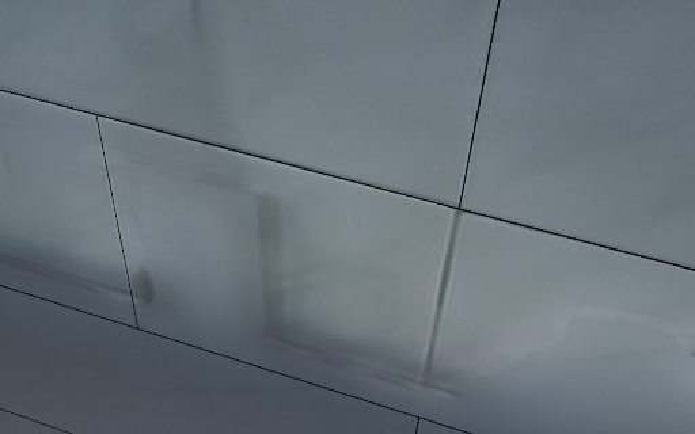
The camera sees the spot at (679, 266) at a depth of 42.7 centimeters.
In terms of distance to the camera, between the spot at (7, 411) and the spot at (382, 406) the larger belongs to the spot at (7, 411).
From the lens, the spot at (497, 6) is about 36.7 centimeters away.
